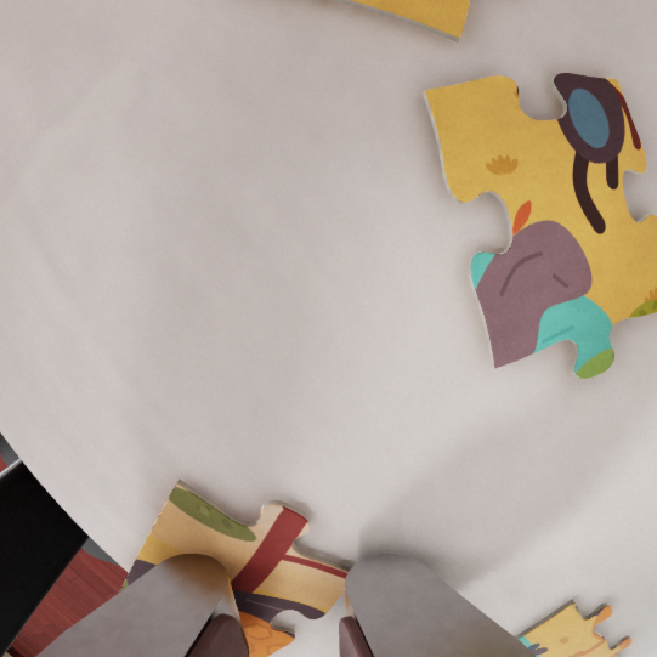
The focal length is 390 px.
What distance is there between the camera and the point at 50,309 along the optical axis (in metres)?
0.07

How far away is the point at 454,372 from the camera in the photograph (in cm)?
7.8

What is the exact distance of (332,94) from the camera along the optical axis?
0.07m

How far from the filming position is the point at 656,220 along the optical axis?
0.07m

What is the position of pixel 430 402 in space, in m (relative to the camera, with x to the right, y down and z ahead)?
(0.021, 0.015, 0.079)

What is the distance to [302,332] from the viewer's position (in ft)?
0.25

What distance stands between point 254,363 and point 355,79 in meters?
0.06

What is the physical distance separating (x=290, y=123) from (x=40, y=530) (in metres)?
0.51

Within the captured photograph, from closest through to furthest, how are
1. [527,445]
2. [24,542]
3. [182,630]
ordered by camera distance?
1. [182,630]
2. [527,445]
3. [24,542]

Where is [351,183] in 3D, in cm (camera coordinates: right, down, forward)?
(0.4, -2.7, 7.1)

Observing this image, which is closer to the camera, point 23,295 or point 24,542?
point 23,295

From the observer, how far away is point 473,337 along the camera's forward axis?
0.08 m

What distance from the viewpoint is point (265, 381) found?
0.257 ft

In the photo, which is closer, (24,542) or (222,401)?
(222,401)

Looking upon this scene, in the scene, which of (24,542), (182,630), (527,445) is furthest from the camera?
(24,542)

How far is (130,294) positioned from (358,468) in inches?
2.43

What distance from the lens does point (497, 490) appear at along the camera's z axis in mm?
83

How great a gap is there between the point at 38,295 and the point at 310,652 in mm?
131

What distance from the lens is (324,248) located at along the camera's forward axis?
0.07 meters

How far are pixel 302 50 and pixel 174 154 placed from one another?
0.03m

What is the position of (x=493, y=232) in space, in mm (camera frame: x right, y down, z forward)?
(33, -19, 72)

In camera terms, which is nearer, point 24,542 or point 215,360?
point 215,360

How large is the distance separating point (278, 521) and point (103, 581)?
1.41m
